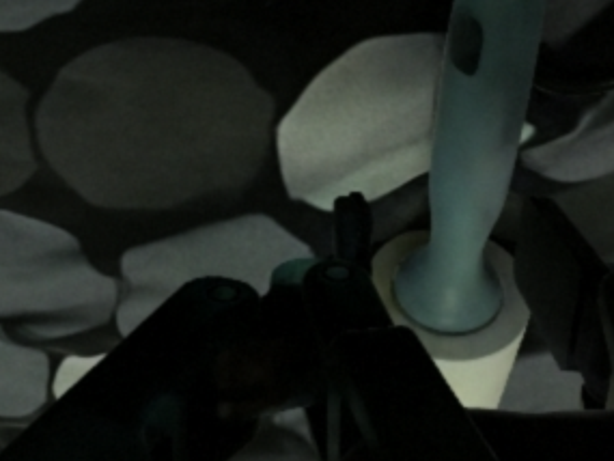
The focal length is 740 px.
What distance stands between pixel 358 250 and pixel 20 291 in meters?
0.232

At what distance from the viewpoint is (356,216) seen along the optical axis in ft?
0.499

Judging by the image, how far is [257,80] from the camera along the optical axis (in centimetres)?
23.3

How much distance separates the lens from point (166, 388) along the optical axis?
9.9 cm

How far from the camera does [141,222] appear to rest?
10.53 inches

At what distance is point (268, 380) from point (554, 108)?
6.32 inches

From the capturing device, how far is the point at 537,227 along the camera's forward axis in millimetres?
156

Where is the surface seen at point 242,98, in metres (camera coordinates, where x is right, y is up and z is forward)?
(-0.021, 0.044, 0.240)

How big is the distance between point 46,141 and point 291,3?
0.306ft

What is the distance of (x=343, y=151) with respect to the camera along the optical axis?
0.815 ft

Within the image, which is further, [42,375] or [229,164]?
[42,375]

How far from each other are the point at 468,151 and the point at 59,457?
0.153 m

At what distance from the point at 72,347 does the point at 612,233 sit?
0.230 meters

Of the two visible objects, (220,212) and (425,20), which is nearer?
(425,20)

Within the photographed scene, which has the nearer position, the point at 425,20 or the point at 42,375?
the point at 425,20

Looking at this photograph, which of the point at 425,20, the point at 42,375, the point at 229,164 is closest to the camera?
the point at 425,20

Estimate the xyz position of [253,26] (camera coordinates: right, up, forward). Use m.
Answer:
(-0.016, 0.061, 0.217)

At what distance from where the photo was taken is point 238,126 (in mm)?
251

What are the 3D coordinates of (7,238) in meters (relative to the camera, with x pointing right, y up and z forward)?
(-0.118, -0.003, 0.288)

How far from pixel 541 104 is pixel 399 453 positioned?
7.22 inches

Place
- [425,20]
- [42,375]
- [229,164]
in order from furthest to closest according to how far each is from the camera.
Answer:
[42,375] > [229,164] > [425,20]

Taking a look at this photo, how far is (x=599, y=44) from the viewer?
222 mm

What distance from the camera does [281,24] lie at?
0.222 m
